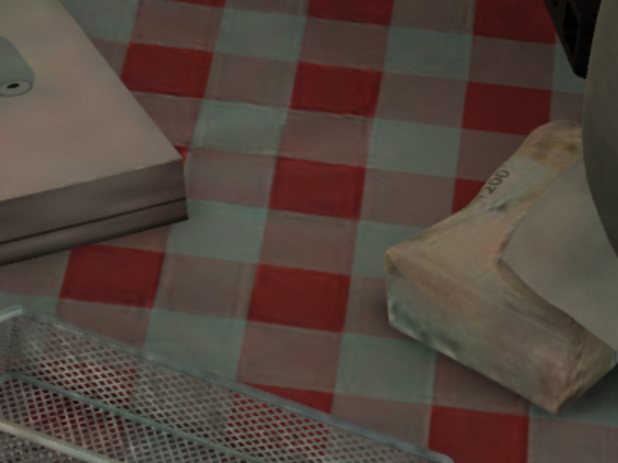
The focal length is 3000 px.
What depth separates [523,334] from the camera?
1.226 metres

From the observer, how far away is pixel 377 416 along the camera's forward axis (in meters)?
1.225

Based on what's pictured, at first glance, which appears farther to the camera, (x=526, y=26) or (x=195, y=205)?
(x=526, y=26)

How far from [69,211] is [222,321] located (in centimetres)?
8.4

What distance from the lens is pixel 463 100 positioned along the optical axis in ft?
4.634

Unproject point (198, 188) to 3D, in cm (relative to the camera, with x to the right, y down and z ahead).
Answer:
(-5.0, -1.9, 134.2)

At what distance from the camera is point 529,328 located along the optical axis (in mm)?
1223

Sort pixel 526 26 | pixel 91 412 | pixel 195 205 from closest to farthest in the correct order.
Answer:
pixel 91 412
pixel 195 205
pixel 526 26

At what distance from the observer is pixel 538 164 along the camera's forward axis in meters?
1.310

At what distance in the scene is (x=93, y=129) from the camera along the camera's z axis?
1314mm

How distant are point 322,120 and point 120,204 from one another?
13.3 cm

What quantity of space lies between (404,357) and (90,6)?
29.5cm

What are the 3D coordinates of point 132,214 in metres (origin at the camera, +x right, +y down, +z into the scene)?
(-0.077, -0.007, 1.306)

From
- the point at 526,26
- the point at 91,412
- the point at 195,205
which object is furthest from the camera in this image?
the point at 526,26

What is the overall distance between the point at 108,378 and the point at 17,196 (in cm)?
10.8

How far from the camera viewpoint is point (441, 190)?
1.354m

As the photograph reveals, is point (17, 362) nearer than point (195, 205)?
Yes

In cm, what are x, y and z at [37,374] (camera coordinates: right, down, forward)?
(-11.1, 5.8, 122.1)

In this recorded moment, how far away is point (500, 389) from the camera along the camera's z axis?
1244mm

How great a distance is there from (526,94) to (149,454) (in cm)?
31.9

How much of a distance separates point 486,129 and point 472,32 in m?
0.082

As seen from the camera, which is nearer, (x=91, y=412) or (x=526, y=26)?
(x=91, y=412)

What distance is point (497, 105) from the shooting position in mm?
1411
